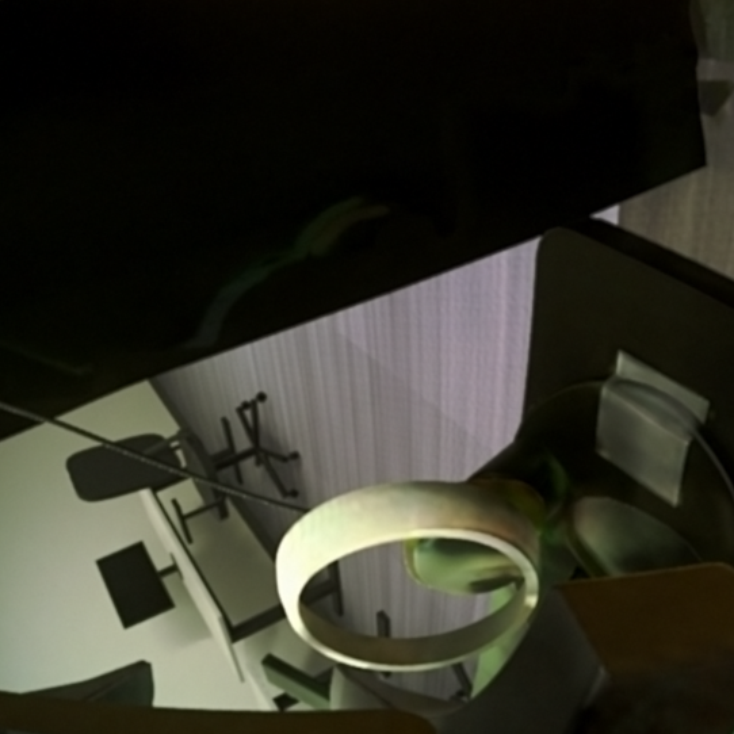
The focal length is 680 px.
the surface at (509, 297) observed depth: 62.6 in
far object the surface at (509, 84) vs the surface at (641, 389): the surface at (509, 84)
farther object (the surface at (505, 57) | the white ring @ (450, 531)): the surface at (505, 57)
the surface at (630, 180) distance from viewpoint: 34.9 in
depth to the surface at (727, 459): 8.0 in
